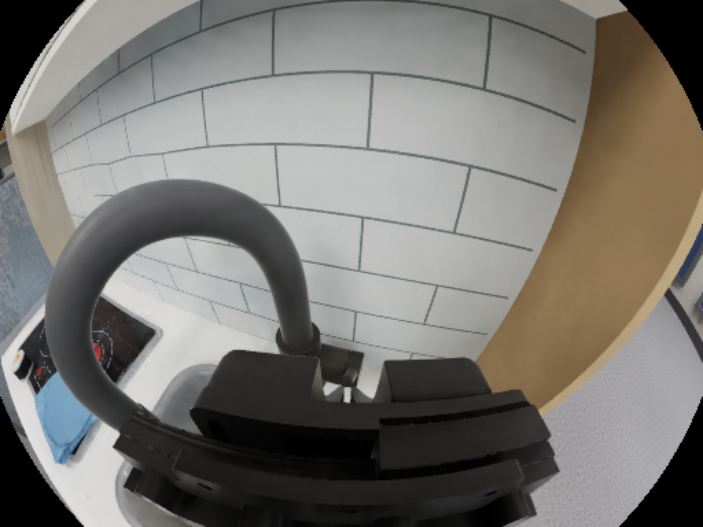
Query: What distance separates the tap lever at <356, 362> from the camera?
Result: About 172 mm
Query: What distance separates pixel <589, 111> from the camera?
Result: About 68 mm
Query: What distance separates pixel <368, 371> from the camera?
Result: About 222 mm
